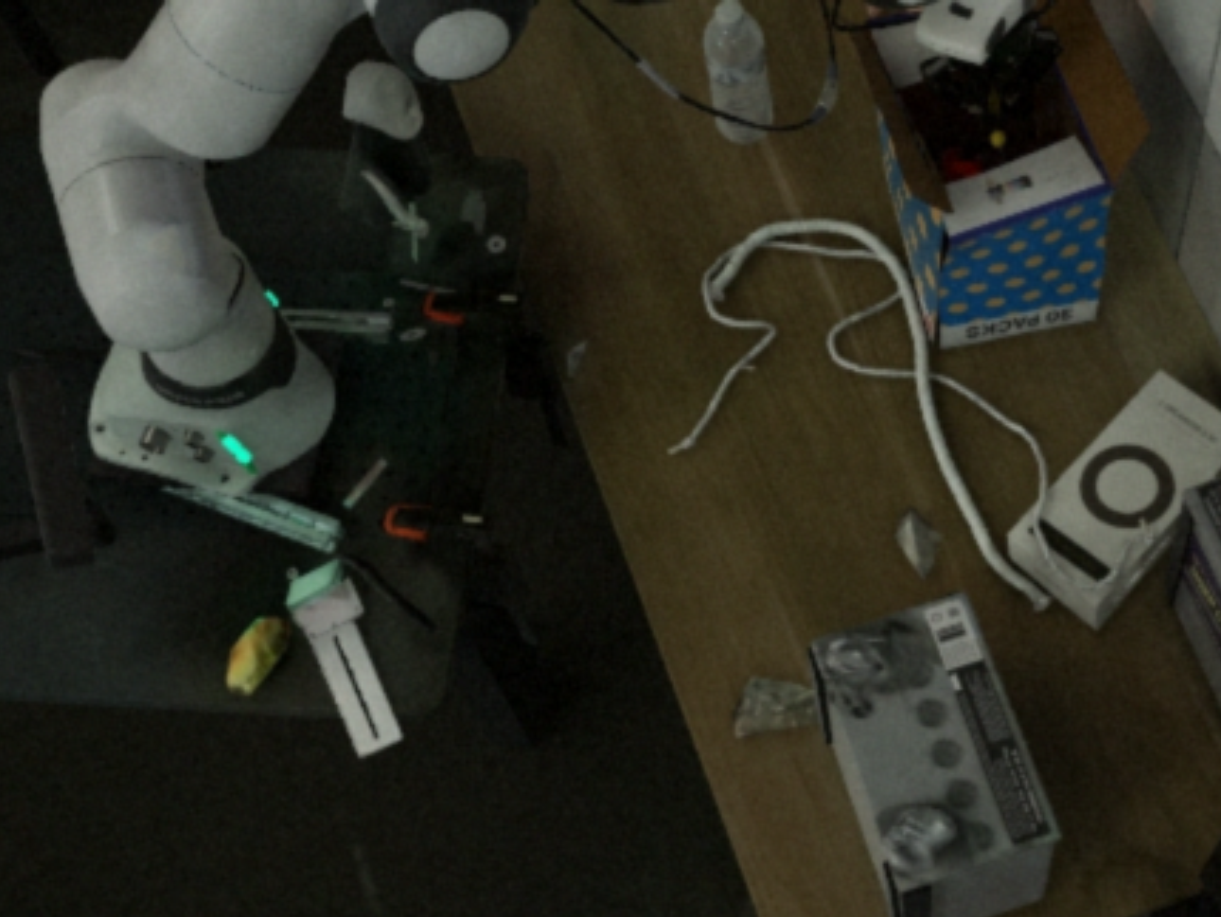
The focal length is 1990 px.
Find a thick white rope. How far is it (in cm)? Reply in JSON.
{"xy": [932, 432], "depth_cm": 197.2}
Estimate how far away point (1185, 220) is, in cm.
201.9
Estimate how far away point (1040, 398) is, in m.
2.00
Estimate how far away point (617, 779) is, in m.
2.59
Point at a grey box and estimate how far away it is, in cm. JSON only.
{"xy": [964, 767], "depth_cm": 162.5}
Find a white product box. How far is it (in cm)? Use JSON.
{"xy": [1157, 435], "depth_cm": 191.5}
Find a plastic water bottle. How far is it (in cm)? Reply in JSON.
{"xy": [742, 49], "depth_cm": 200.4}
